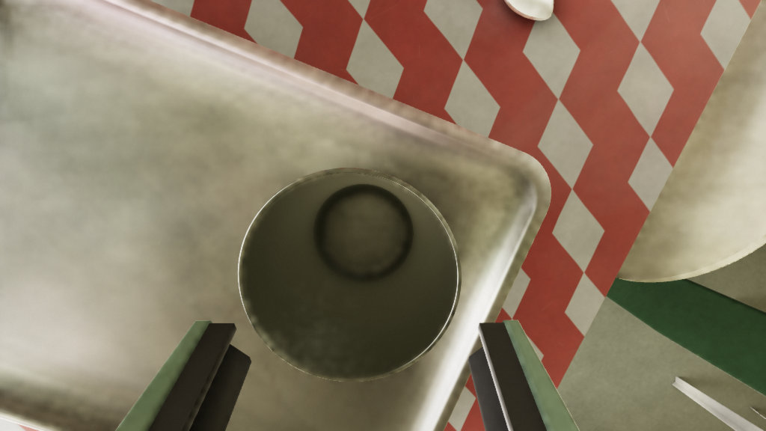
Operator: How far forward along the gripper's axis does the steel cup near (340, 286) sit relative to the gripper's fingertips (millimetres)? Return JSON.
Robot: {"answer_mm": 35}
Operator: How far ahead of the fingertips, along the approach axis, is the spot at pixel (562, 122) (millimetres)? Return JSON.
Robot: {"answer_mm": 188}
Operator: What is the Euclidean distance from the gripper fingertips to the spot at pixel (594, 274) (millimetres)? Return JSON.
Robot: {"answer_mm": 269}
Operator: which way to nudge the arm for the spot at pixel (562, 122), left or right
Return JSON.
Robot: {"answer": "right"}
